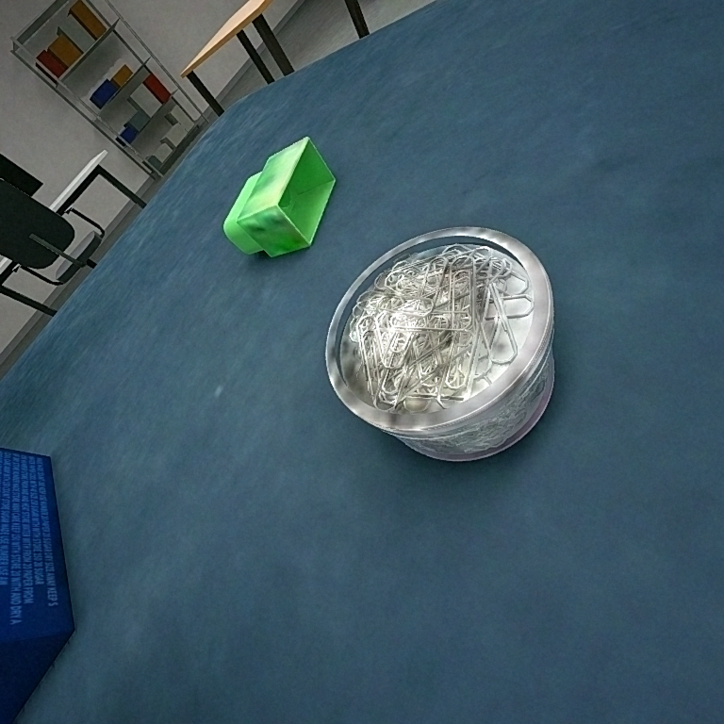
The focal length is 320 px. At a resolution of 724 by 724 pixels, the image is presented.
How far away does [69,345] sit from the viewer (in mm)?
371

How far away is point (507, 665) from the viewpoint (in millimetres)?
70

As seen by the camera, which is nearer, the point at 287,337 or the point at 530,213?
the point at 530,213

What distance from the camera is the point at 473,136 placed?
0.540 ft

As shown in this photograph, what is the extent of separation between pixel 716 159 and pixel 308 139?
0.190 metres

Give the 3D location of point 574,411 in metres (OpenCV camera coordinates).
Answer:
(0.058, 0.013, 0.086)

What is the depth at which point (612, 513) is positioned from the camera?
0.073 metres

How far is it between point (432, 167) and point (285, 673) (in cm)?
22.0

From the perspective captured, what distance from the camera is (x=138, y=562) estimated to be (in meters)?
0.145

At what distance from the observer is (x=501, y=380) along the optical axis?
0.064 metres

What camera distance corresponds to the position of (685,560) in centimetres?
6.4

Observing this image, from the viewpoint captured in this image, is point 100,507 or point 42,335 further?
point 42,335

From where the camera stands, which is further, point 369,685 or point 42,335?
point 42,335

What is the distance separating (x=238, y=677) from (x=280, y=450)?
0.231 feet

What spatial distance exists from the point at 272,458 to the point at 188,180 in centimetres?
49.0

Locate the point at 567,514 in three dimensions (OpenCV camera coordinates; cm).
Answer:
(5.0, 3.7, 7.7)

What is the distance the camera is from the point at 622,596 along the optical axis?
0.218ft

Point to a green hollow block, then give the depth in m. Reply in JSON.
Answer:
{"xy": [275, 216], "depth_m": 0.180}
